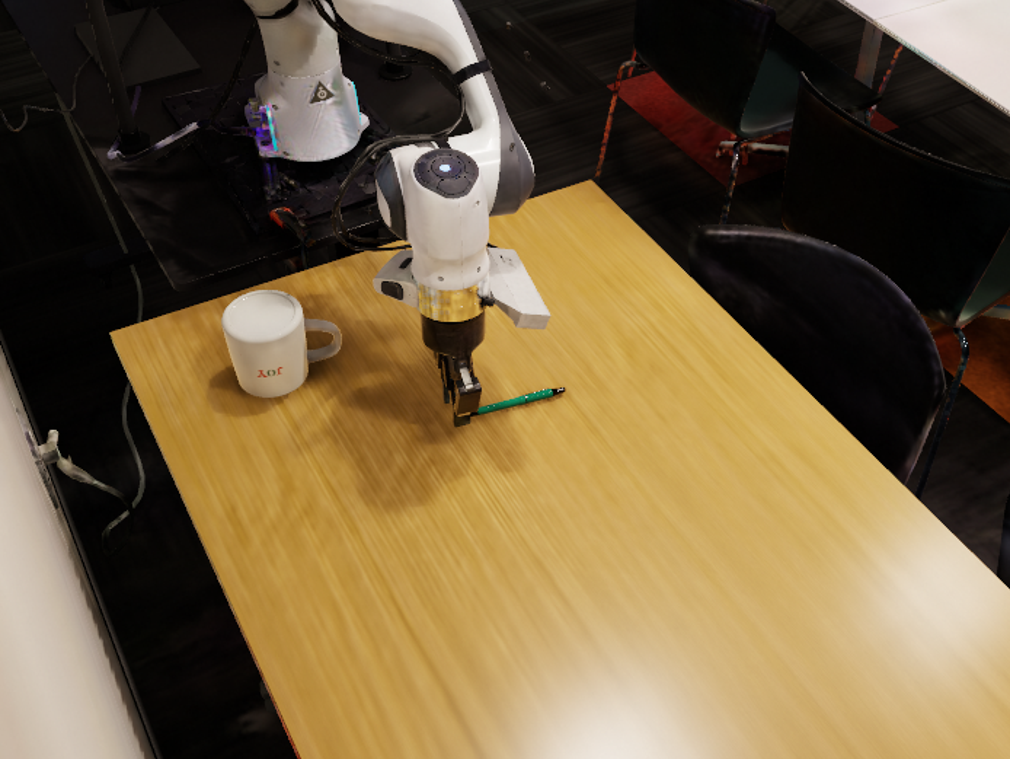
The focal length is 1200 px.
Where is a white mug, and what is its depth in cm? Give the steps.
Pixel: (275, 321)
Edges: (236, 298), (306, 375)
Size in pixels = √((306 − 236)² + (375 − 298)²) = 104 px
True size ≈ 13.1 cm
Depth = focal length × true size / size in pixels = 1200 × 13.1 / 104 = 151.2 cm
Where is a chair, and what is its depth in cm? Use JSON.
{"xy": [869, 174], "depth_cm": 205.1}
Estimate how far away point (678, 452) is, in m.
1.474
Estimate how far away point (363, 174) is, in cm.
193.5
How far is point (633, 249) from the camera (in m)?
1.767
